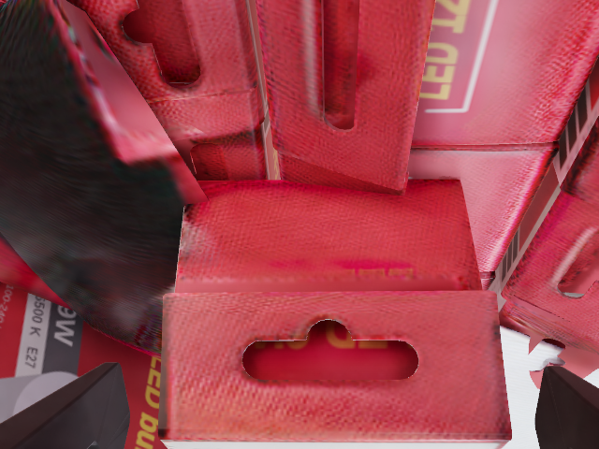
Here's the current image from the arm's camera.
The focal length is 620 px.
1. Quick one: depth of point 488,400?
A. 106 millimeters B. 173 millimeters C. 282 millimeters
A
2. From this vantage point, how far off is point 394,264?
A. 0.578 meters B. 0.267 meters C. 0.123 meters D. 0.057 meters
C
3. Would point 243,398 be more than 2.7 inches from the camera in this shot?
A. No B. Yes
B
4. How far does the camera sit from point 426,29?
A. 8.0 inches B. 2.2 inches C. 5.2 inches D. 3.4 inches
D
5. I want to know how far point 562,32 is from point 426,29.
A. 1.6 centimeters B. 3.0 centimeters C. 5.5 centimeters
B
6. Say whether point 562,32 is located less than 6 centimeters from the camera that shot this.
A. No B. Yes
A
